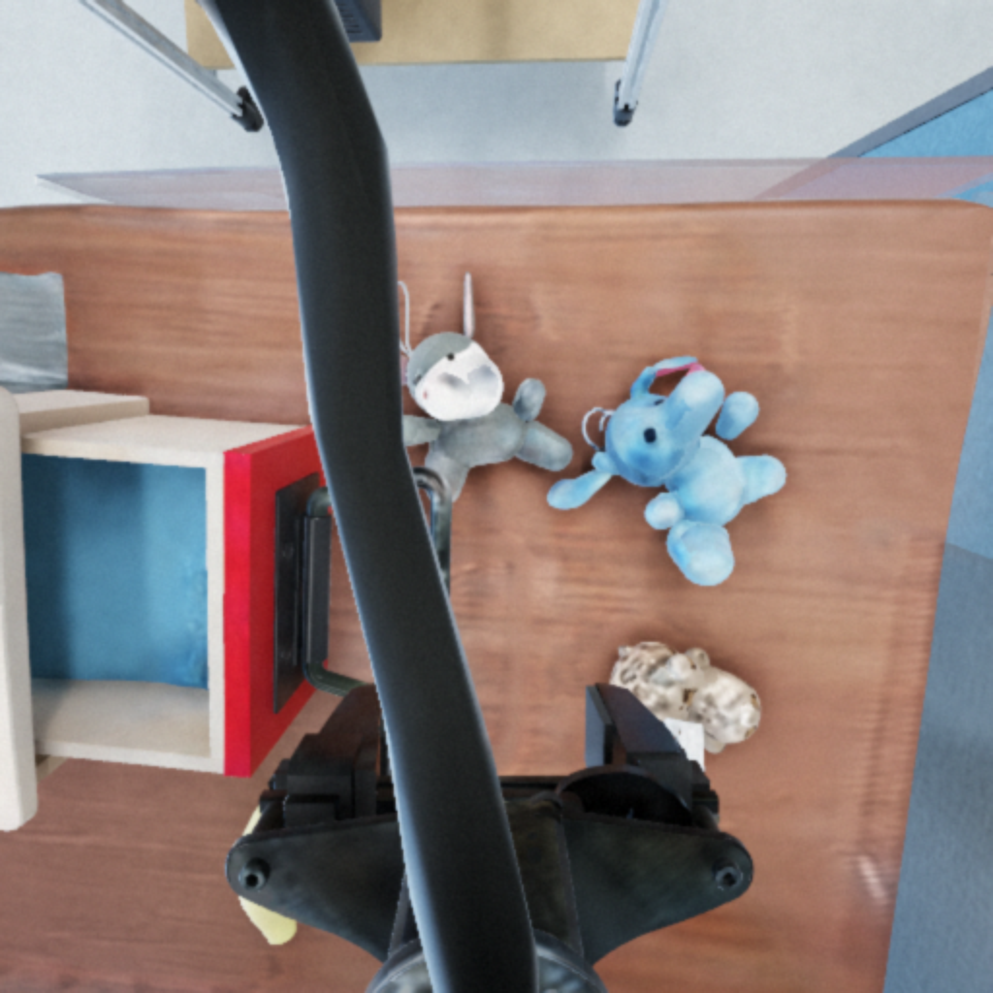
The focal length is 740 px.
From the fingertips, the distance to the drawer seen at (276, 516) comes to 10.7 centimetres.
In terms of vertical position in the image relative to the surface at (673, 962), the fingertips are further up.
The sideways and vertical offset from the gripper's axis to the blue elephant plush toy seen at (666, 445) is 6.4 centimetres right and 7.2 centimetres up.
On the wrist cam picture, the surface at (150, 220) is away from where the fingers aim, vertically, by 16.3 centimetres up.
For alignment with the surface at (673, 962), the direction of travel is right.
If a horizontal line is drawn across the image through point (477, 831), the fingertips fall above it.
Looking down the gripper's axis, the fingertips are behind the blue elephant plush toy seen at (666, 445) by 7.7 centimetres.
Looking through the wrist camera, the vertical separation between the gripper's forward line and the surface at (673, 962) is 18.1 centimetres down.
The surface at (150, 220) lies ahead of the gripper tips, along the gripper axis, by 12.5 centimetres.
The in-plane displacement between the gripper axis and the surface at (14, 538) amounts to 15.2 centimetres left and 4.5 centimetres up.
